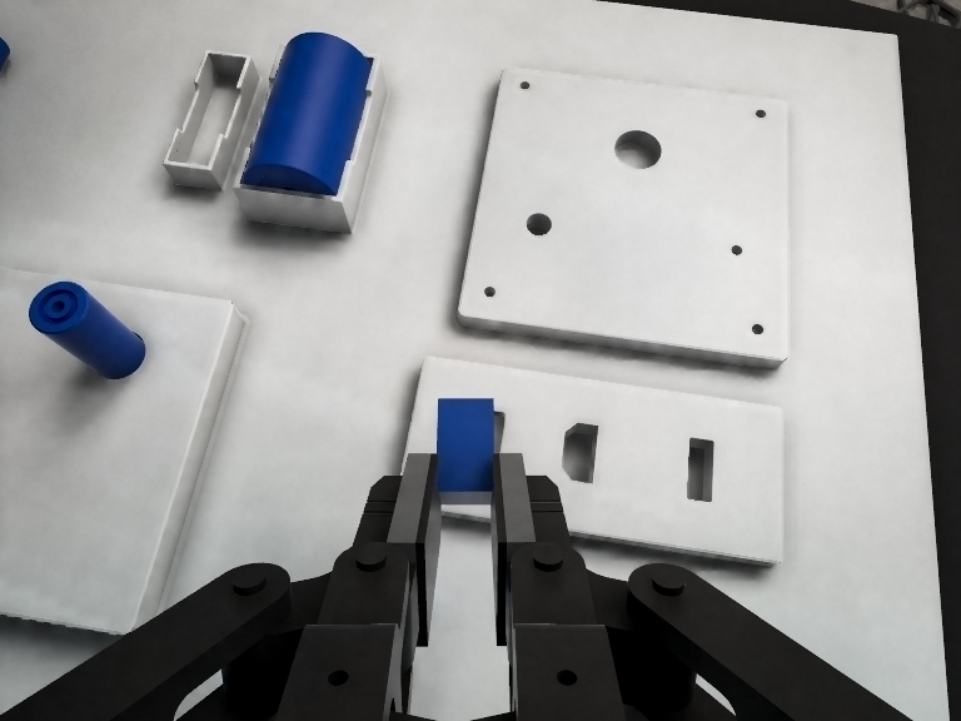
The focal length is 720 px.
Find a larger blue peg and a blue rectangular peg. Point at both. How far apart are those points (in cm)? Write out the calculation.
Larger blue peg: at (51, 313), depth ≈ 19.6 cm
Blue rectangular peg: at (464, 460), depth ≈ 15.5 cm
Offset across the image ≈ 11.9 cm
Depth offset = 19.6 − 15.5 = 4.1 cm
Total distance = √(offset across the image² + depth offset²) = √(11.9² + 4.1²) = 12.6 cm
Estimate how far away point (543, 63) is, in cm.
29.1
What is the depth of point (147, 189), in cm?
26.9
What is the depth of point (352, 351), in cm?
24.5
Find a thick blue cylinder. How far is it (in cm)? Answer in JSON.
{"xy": [292, 124], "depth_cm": 23.9}
